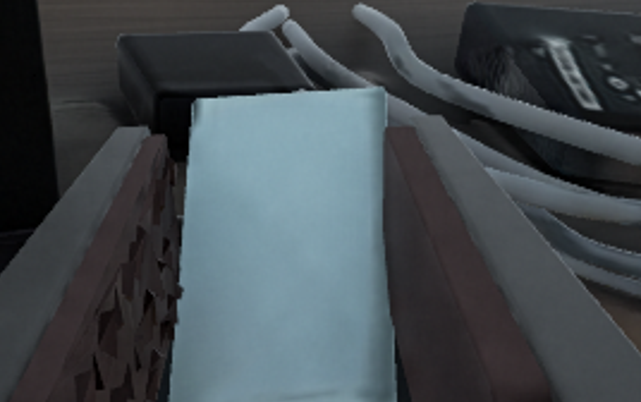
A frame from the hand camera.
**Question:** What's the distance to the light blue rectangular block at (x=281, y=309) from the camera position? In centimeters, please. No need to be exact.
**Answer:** Roughly 9 cm

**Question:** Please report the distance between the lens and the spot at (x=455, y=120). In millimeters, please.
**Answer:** Roughly 278 mm

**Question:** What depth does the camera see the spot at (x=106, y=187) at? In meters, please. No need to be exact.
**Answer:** Roughly 0.08 m

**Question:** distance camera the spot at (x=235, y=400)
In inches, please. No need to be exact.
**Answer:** Roughly 3 in

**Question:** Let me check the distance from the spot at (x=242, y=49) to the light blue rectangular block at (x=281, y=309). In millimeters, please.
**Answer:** Roughly 174 mm

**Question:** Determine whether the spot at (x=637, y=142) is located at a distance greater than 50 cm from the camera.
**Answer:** No

